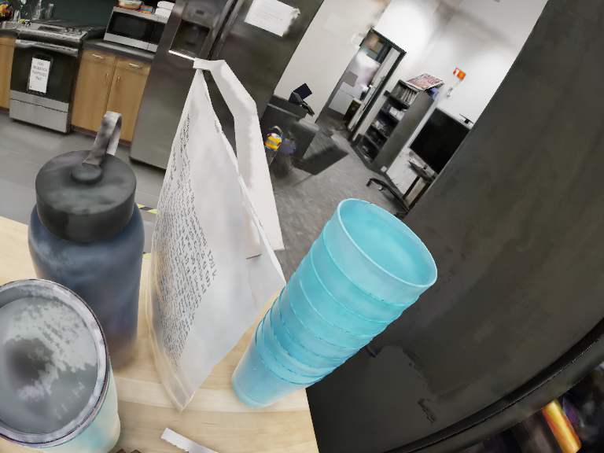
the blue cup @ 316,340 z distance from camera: 17.4 centimetres
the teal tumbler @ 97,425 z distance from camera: 8.7 centimetres
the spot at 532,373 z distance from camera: 29.7 centimetres
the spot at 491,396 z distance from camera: 34.2 centimetres
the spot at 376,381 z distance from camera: 54.0 centimetres
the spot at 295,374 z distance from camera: 19.9 centimetres
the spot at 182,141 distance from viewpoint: 20.4 centimetres
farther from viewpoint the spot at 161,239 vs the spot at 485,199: The spot at 485,199
